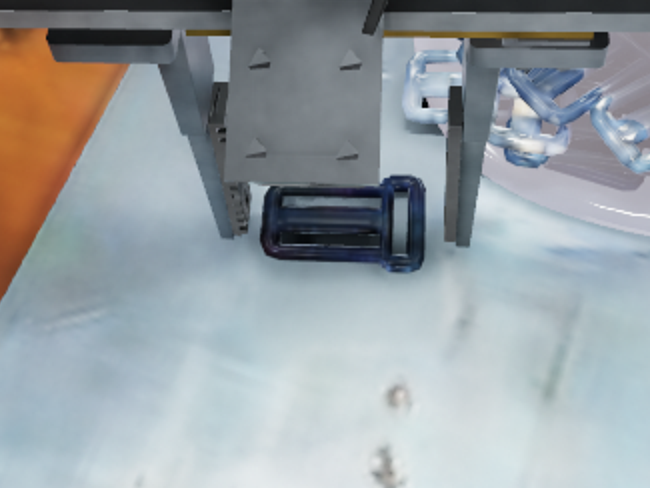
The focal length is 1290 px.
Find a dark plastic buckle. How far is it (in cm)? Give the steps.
Pixel: (277, 215)
Endpoints: (262, 224), (425, 224)
Size in pixels = 425 - 262 = 163 px
Physical size: about 4.3 cm
Distance = focal length * physical size / size in pixels = 1290 * 4.3 / 163 = 34.0 cm
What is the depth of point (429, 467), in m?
0.310
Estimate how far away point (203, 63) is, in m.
0.293
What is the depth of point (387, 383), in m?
0.323
